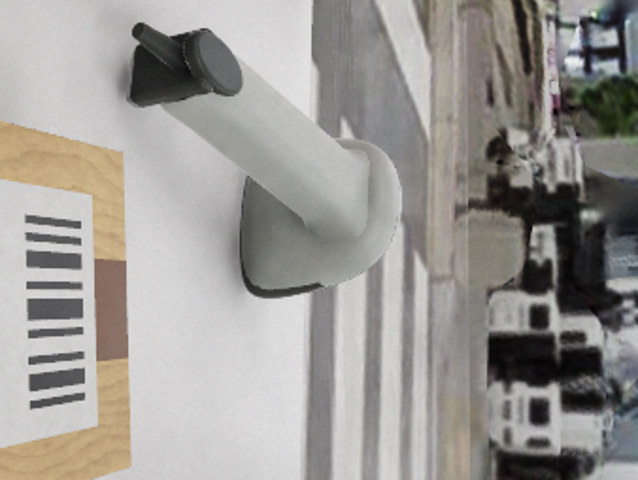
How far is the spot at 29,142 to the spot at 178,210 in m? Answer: roughly 0.209 metres
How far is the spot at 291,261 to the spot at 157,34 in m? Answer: roughly 0.157 metres
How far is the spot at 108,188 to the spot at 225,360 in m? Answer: roughly 0.233 metres
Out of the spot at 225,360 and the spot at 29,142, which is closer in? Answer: the spot at 29,142
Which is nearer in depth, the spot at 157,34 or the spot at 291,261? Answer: the spot at 157,34
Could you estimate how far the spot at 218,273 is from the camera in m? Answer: roughly 0.513 metres
